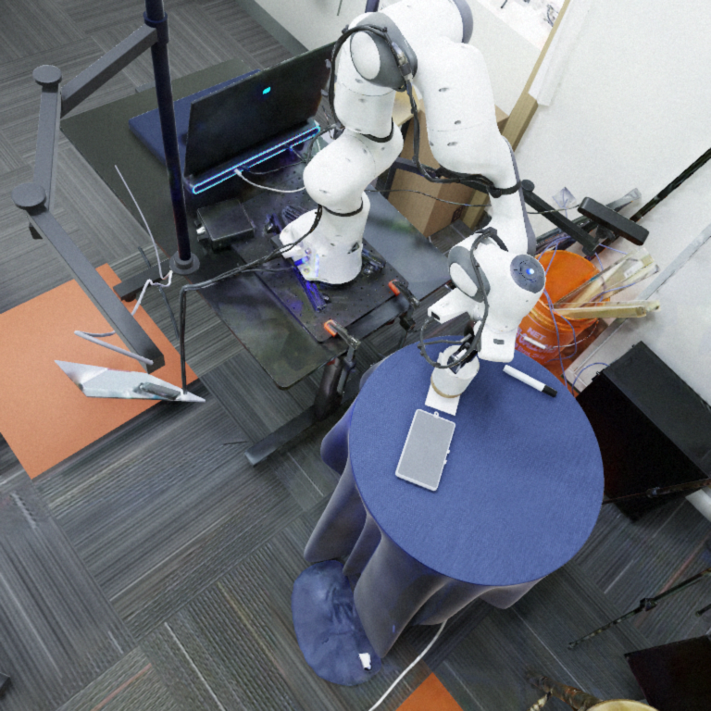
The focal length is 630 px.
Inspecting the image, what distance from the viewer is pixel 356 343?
1478mm

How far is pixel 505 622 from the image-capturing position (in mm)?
1990

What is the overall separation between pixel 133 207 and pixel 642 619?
2002mm

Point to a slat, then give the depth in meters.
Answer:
(628, 312), 1.940 meters

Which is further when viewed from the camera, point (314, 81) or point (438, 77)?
point (314, 81)

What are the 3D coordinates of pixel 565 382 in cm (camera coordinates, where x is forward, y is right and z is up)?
(237.8, 78.8, -10.3)

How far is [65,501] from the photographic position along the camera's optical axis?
1957mm

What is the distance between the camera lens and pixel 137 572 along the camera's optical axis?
1.889m

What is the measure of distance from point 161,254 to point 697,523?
2231mm

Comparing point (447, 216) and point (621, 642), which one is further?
point (447, 216)

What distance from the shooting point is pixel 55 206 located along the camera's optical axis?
250.3 centimetres

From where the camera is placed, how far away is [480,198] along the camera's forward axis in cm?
266.7

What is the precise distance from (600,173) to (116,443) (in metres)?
1.891

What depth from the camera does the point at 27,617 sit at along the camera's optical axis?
1.784 m

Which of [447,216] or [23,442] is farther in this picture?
[447,216]

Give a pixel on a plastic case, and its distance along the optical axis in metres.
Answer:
(437,436), 1.426 metres

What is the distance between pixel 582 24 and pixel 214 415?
173.3 cm

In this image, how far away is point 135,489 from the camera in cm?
201.0

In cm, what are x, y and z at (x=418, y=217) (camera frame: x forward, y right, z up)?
(264.0, 26.5, 57.8)
